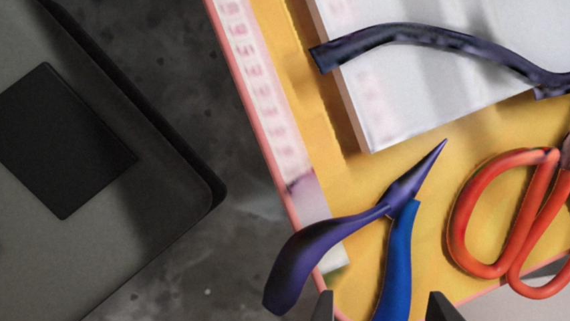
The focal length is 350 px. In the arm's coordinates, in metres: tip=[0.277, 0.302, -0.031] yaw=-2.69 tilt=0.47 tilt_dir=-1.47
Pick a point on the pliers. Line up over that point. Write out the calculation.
Pliers: at (403, 214)
Spot straight below the gripper: (341, 237)
Error right in the picture ≈ 0.031 m
Error up in the picture ≈ 0.009 m
Picture right, in the arm's axes = (cos(yaw), sin(yaw)) = (cos(-2.69), sin(-2.69)) = (-0.900, -0.436)
Picture up, in the arm's axes = (-sin(yaw), cos(yaw)) = (0.436, -0.900)
Move = error right * picture right + error up * picture up = 0.031 * (-0.900, -0.436) + 0.009 * (0.436, -0.900) = (-0.024, -0.022) m
New position = tip + move = (0.277, 0.302) + (-0.024, -0.022) = (0.253, 0.280) m
Distance to move = sqrt((-0.024)^2 + (-0.022)^2) = 0.033 m
Lined up before the move (within 0.02 m)? 0.033 >= 0.02, so no
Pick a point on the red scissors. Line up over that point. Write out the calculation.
Red scissors: at (566, 181)
Spot straight below the gripper: (341, 237)
Error right in the picture ≈ 0.122 m
Error up in the picture ≈ 0.024 m
Picture right, in the arm's axes = (cos(yaw), sin(yaw)) = (cos(-2.69), sin(-2.69)) = (-0.900, -0.436)
Picture up, in the arm's axes = (-sin(yaw), cos(yaw)) = (0.436, -0.900)
Move = error right * picture right + error up * picture up = 0.122 * (-0.900, -0.436) + 0.024 * (0.436, -0.900) = (-0.099, -0.075) m
New position = tip + move = (0.277, 0.302) + (-0.099, -0.075) = (0.178, 0.227) m
Distance to move = sqrt((-0.099)^2 + (-0.075)^2) = 0.124 m
Lined up before the move (within 0.02 m)? 0.124 >= 0.02, so no
